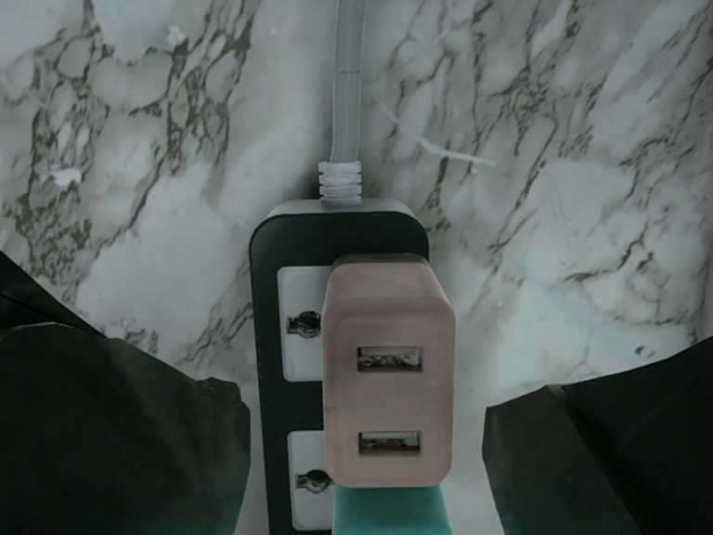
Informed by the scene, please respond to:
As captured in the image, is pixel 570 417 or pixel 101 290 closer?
pixel 570 417

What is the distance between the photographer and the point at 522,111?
0.17 metres

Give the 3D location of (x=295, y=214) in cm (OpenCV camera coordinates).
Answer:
(-1.6, -1.4, 15.0)

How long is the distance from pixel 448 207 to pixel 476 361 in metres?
0.05

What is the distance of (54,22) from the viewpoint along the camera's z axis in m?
0.17

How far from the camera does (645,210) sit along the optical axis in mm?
181

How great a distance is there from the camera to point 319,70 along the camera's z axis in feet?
0.56

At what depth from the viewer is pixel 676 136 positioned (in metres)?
0.18

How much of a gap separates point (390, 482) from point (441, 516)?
18 millimetres

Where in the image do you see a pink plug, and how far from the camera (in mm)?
(382, 350), 110 mm

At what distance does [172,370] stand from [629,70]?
165 mm

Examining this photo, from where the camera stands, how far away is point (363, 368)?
0.366ft

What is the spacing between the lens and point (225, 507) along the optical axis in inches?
3.36

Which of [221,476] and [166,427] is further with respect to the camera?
[221,476]

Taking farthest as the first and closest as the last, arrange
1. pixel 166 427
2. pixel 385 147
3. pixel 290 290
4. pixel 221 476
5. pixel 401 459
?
pixel 385 147
pixel 290 290
pixel 401 459
pixel 221 476
pixel 166 427

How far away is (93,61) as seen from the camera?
169 millimetres

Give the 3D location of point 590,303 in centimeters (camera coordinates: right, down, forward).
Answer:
(7.9, 1.2, 18.9)
